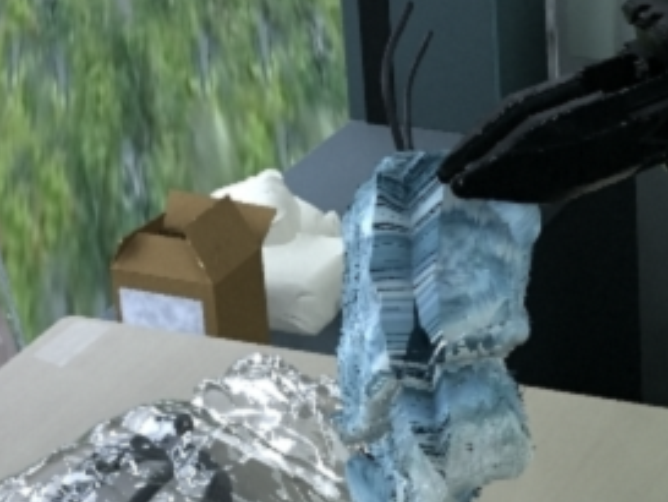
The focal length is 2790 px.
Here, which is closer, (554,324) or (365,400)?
(365,400)

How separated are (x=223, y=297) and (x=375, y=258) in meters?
1.288

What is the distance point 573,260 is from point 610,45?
220 millimetres

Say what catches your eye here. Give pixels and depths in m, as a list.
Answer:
- blue towel [419,326]: 0.909 m

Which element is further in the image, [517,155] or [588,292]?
[588,292]

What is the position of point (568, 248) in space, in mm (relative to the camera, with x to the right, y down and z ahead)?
(221, -2, 2622)

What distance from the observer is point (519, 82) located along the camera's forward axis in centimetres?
268.8

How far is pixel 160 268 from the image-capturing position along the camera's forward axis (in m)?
2.191

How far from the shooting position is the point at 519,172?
874 mm

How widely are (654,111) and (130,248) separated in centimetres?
136.4

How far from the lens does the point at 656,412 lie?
4.764 ft

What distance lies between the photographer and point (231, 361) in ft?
5.060

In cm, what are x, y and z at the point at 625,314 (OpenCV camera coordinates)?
(29.1, 6.4, 277.9)

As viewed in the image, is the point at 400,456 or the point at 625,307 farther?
the point at 625,307

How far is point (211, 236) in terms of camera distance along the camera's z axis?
7.189 ft

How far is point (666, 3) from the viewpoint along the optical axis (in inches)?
34.90

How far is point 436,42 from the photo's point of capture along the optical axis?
8.733 ft

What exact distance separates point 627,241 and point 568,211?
16.6 cm
